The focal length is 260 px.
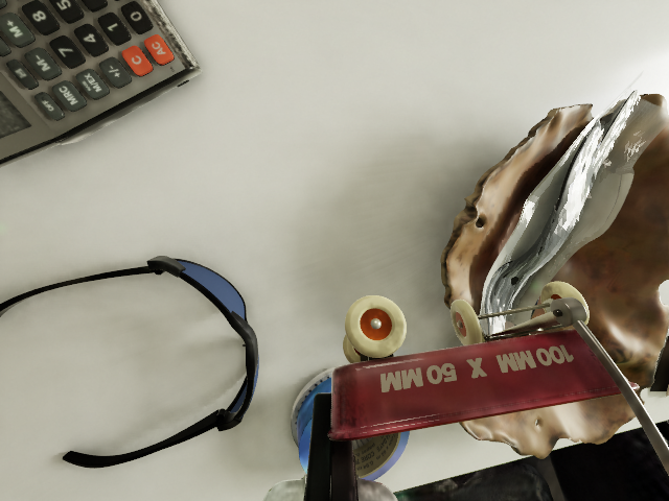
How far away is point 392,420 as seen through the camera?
76 mm

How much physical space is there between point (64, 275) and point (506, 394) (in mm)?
258

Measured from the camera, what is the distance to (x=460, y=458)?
294 millimetres

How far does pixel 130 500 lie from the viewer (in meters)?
0.219

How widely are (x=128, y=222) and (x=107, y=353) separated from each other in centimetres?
10.0

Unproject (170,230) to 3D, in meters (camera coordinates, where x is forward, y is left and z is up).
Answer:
(0.186, 0.117, 0.015)

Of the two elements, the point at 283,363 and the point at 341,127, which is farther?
the point at 283,363

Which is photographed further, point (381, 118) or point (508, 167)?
point (381, 118)

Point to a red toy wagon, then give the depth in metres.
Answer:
[525, 378], 0.082 metres

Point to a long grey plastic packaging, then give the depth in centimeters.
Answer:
(563, 218), 19.0 centimeters

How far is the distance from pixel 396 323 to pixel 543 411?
0.272m

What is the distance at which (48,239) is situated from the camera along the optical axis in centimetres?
17.1

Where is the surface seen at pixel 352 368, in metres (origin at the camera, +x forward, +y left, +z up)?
(0.085, -0.006, -0.039)

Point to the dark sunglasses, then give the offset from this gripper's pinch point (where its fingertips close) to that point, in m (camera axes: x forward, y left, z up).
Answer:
(180, 267), offset (0.057, 0.094, 0.052)

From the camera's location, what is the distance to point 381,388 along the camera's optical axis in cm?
8.1

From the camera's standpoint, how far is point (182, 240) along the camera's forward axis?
0.189 metres

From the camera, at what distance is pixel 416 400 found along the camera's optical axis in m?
0.079

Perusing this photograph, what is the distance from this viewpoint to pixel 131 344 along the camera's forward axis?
0.195m

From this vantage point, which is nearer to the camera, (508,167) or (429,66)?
(508,167)

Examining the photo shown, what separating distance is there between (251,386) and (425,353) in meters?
0.139
